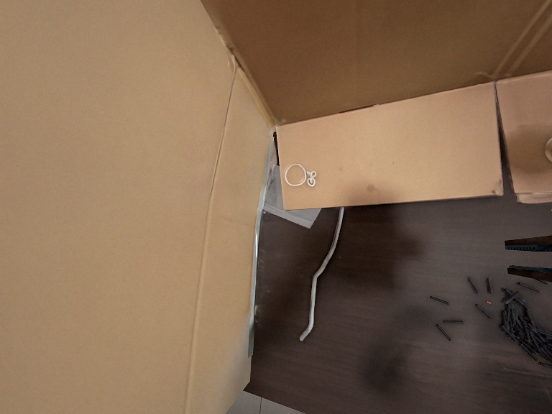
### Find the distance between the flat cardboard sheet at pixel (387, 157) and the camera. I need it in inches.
15.0

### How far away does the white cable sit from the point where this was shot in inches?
15.0

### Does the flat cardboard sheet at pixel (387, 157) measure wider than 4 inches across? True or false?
True

